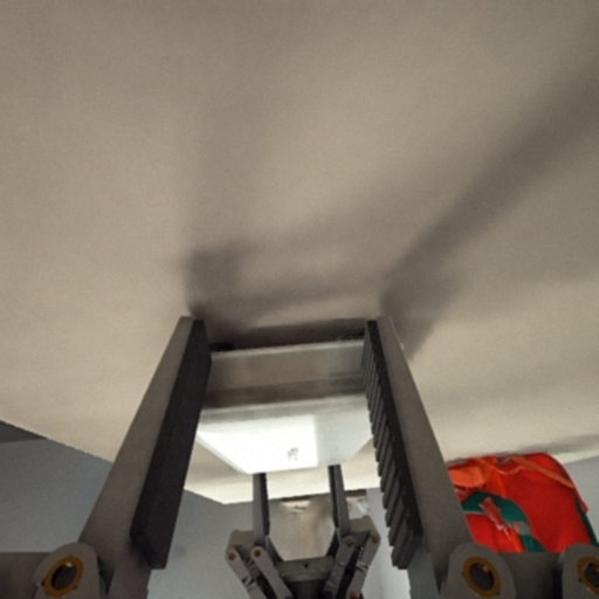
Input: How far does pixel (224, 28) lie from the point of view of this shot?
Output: Approx. 5.9 centimetres
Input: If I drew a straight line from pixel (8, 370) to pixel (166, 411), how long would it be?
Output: Approx. 10.0 centimetres
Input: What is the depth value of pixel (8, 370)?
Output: Approx. 15.8 centimetres
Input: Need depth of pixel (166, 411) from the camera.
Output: Approx. 10.0 centimetres
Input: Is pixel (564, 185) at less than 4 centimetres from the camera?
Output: Nope
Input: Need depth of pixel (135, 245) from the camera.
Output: Approx. 10.0 centimetres
